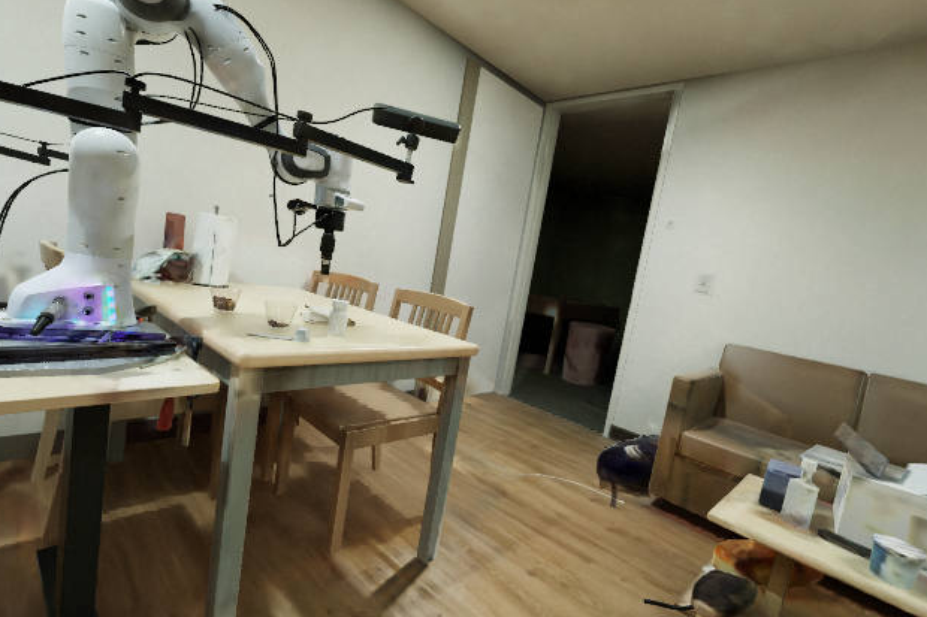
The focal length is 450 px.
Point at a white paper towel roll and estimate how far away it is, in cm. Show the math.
Position in the image: (225, 232)
Edges: (207, 285), (218, 215)
Apparent span = sqrt((218 - 207)^2 + (285 - 215)^2) = 71 px
Real span: about 28.0 cm
Distance from the camera = focal length * real span / apparent span = 450 * 28.0 / 71 = 177.5 cm
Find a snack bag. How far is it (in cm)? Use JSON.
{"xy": [160, 260], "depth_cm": 166.4}
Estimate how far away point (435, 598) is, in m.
1.38
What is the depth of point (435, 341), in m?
1.41
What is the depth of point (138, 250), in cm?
188.7
